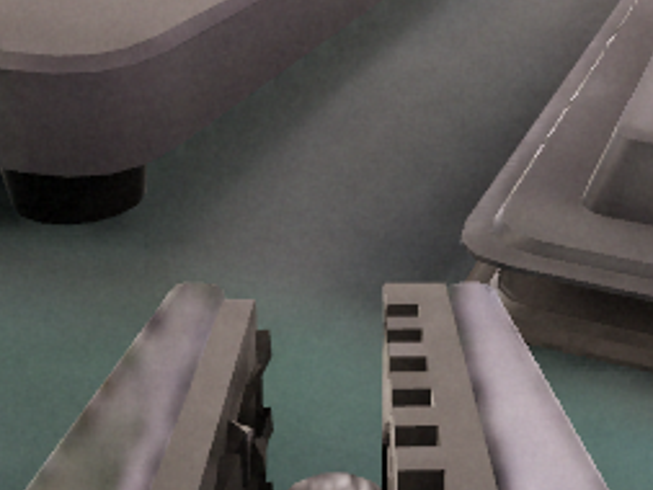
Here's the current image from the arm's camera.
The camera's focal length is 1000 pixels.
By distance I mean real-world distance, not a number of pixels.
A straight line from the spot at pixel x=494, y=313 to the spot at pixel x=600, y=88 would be 0.098m long.
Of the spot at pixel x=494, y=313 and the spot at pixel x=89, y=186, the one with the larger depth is the spot at pixel x=89, y=186.
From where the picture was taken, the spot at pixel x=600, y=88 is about 0.148m away.
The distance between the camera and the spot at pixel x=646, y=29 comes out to 0.174m.
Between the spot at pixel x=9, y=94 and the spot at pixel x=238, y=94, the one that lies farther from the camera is the spot at pixel x=238, y=94.
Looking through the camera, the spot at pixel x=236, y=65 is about 0.133m away.
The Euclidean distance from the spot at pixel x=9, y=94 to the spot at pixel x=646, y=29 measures 0.112m.
